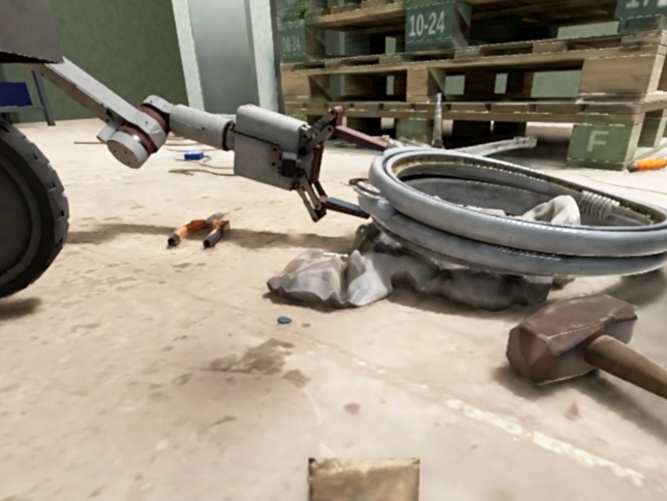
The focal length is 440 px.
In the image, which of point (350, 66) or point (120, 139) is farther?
point (350, 66)

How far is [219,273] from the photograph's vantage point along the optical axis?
49.4 centimetres

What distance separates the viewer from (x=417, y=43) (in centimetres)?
131.8

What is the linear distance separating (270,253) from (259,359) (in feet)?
0.797

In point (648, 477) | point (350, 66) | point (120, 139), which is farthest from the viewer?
point (350, 66)

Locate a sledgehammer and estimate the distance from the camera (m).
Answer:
[586, 341], 0.271 m

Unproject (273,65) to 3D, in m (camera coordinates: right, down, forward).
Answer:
(-0.219, -0.706, 1.888)

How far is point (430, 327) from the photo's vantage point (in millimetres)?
360

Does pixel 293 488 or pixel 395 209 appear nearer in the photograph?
pixel 293 488

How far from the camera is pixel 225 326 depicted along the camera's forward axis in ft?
1.237

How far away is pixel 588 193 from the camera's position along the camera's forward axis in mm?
577

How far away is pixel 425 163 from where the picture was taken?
616mm

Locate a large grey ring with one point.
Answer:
(443, 226)

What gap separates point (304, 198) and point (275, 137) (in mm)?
81

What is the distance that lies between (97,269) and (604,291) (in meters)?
0.544

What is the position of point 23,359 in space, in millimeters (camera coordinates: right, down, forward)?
(-232, 87, 340)

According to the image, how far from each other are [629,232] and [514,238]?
99mm

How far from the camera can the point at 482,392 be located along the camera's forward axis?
274 mm

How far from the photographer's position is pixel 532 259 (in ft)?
1.215
